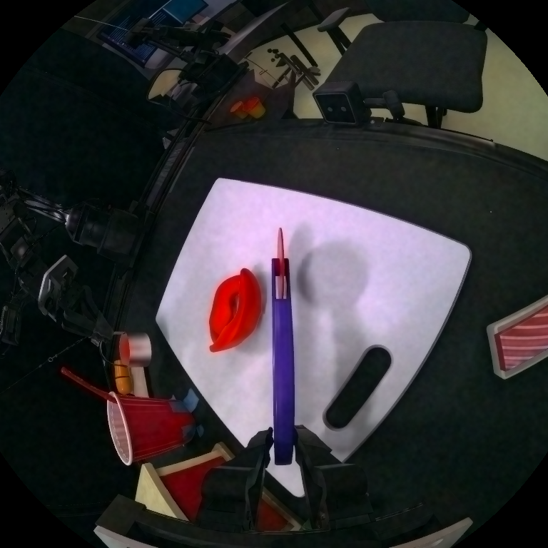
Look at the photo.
(1) How far is the orange curved toy at pixel (240, 285) to the red utensil at pixel (108, 397)?
Solution: 222 mm
(2) What distance separates the point at (383, 56) from the camera?
Solution: 383 mm
(3) what is distance of the point at (86, 120) to the camera
Solution: 367 mm
(4) What is the true 3D distance from the point at (366, 145) to the short cylinder at pixel (130, 351)?
Solution: 387 mm
(5) the depth at the dough tub at pixel (251, 108)?
Solution: 590 mm
(6) So how far away from us is the red utensil at pixel (108, 397) in this picture?
Solution: 192 mm
(7) Between the striped toy meat slice at pixel (516, 345) and the point at (128, 193), which is further from where the shot was taken?
Solution: the point at (128, 193)
(8) Determine whether the short cylinder at pixel (130, 351) is positioned farther from the camera than the red cup at pixel (161, 428).
Solution: yes
